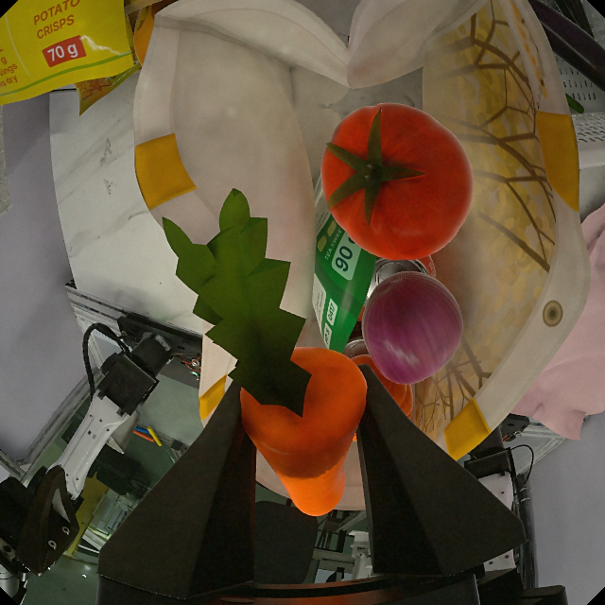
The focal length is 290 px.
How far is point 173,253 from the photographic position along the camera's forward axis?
1.247 ft

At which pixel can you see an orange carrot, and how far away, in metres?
[288, 423], 0.071 metres

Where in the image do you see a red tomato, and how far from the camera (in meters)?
[389, 203], 0.108 meters

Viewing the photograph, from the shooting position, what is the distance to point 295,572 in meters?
1.131

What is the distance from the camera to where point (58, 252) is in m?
0.466

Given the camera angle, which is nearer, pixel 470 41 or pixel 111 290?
pixel 470 41

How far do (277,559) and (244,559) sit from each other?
1.827m

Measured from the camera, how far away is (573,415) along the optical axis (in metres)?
0.329

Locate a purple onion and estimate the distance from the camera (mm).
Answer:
(420, 346), 142 mm

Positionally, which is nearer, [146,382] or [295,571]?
[146,382]

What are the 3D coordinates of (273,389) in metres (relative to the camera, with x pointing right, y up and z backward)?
(-0.008, -0.023, -0.073)

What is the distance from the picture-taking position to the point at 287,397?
7.1 cm

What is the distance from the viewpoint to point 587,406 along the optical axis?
30.8 cm

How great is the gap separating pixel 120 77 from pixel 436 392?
45.4 cm

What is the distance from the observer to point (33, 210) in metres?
0.368

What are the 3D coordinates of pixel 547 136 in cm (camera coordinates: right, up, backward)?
(8.7, 5.9, -6.3)

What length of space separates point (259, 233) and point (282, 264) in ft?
0.034

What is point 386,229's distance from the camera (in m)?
0.114

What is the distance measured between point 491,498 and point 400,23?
0.155 metres
